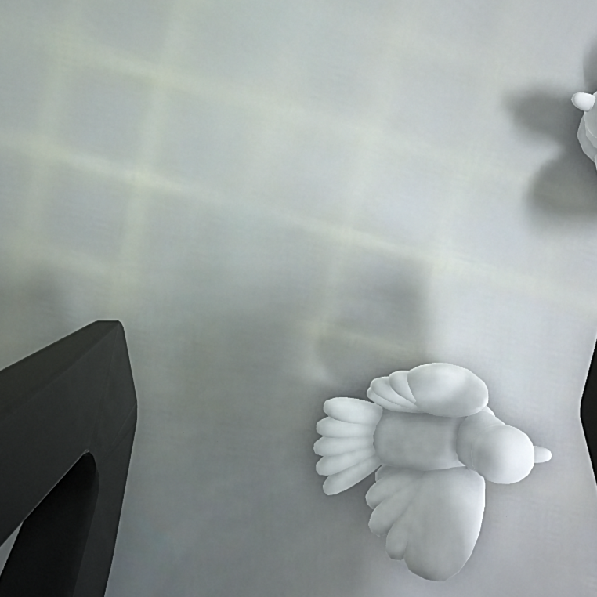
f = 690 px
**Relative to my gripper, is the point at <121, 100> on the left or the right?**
Left.

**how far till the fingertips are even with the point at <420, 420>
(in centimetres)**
Approximately 1.4 centimetres.

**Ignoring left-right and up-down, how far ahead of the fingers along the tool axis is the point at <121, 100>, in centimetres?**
Approximately 4.1 centimetres.

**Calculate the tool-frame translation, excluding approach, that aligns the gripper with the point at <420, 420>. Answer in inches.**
Right by 0.4 inches; down by 0.9 inches.

